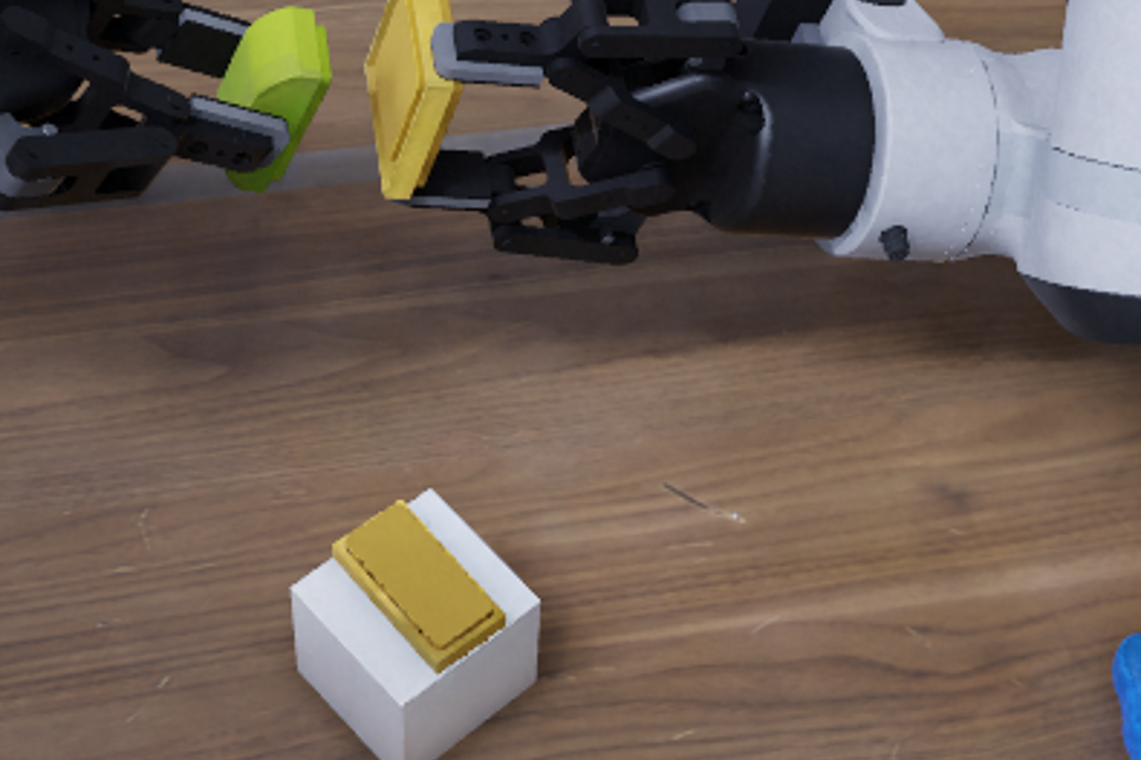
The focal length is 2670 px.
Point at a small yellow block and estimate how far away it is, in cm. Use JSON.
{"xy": [408, 562], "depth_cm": 99.4}
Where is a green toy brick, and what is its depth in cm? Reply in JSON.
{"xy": [281, 56], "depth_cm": 91.1}
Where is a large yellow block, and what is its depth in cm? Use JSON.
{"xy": [400, 65], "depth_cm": 96.4}
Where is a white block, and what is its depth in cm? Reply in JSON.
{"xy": [400, 703], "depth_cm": 97.4}
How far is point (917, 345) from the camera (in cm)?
118.9
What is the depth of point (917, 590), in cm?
111.1
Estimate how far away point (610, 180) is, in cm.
99.8
